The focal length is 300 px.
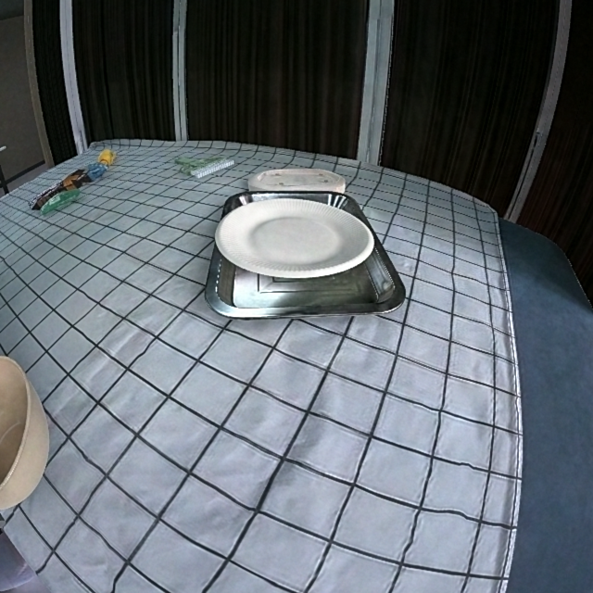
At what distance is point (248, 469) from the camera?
6.38 inches

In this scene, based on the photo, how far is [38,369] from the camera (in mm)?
194

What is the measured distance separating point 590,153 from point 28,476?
2.963ft

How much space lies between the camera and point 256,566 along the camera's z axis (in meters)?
0.116

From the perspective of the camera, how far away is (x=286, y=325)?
0.829 ft

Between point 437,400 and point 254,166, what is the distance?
20.75 inches

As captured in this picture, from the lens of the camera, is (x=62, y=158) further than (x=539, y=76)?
Yes

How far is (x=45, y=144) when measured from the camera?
1.021 m

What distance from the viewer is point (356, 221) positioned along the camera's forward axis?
35.5 centimetres

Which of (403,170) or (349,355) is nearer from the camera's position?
(349,355)

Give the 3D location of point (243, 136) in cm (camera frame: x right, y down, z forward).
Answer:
(-13.3, -39.9, 66.3)

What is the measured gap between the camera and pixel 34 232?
1.232 ft

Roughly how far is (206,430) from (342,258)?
0.201 metres

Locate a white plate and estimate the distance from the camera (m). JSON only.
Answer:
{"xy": [259, 237], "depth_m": 0.330}

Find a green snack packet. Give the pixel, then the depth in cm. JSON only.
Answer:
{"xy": [54, 205], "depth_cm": 42.4}

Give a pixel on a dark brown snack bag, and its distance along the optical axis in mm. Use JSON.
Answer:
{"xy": [77, 182], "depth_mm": 492}

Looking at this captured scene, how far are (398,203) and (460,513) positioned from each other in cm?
44.0

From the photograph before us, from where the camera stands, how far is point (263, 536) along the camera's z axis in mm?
131

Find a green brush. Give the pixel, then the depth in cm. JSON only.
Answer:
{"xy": [216, 165], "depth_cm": 54.0}

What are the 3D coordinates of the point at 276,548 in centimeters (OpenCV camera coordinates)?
(-1.1, 14.2, 12.5)

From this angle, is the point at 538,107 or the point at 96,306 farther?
the point at 538,107
